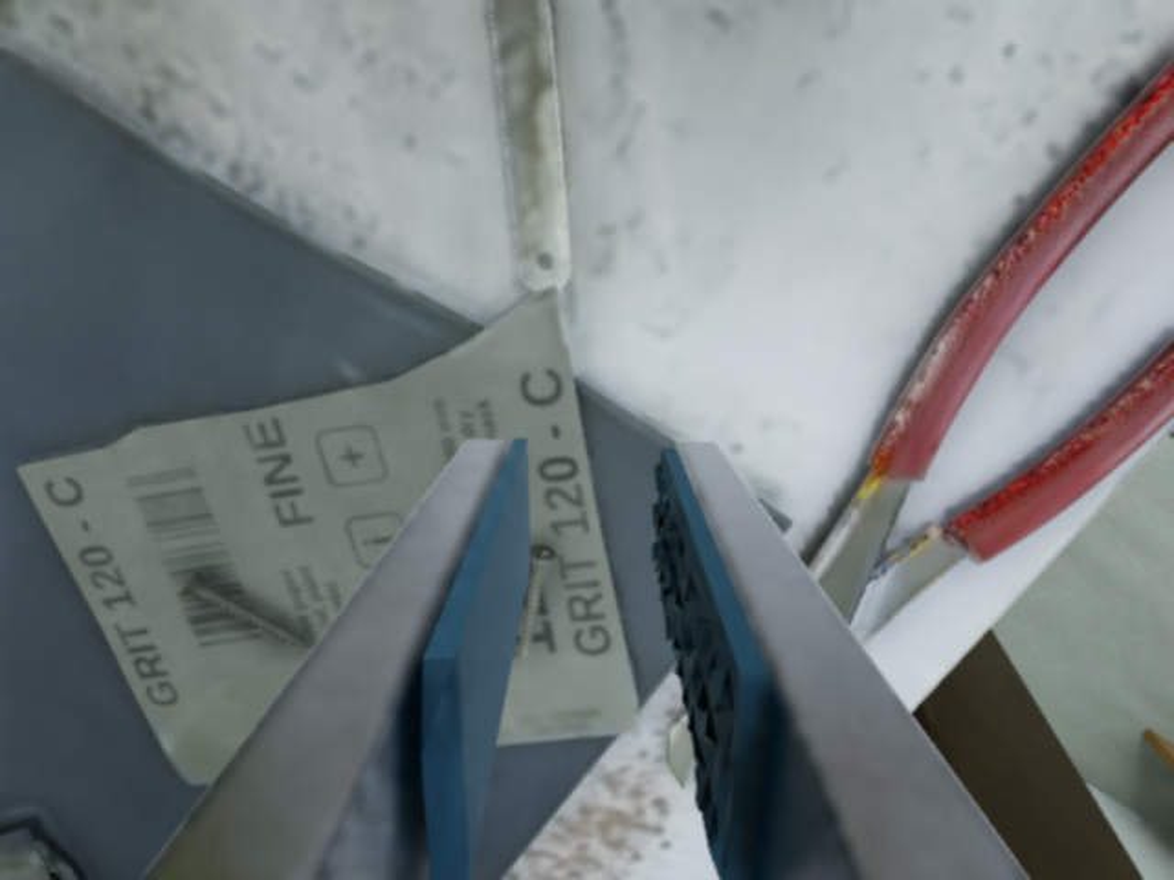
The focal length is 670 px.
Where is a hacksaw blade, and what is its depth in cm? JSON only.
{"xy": [532, 120], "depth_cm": 14.8}
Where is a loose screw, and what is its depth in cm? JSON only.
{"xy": [215, 596], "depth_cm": 18.3}
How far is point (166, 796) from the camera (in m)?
0.218
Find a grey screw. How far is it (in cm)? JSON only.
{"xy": [536, 583], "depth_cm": 17.9}
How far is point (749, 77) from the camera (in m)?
0.146
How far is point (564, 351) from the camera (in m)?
0.161
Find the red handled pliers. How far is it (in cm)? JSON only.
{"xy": [1035, 264], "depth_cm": 14.7}
